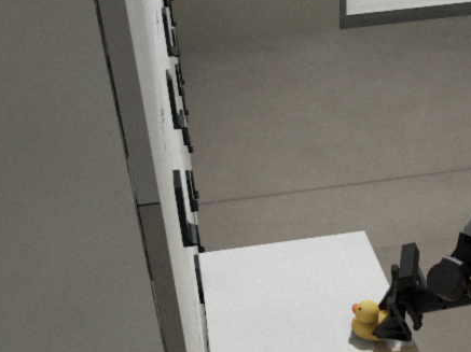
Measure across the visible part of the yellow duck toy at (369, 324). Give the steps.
Actual size ≈ 7.8 cm
Edge pixels: (369, 300), (369, 340)
Size in pixels = 340 − 300 = 40 px
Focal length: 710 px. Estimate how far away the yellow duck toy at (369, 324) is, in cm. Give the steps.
Distance from the camera = focal length × actual size / size in pixels = 710 × 7.8 / 40 = 138.4 cm
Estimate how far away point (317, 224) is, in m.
3.042
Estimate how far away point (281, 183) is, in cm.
333.8
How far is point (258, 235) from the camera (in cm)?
300.2
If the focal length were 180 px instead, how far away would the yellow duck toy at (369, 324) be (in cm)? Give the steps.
Distance from the camera = focal length × actual size / size in pixels = 180 × 7.8 / 40 = 35.1 cm
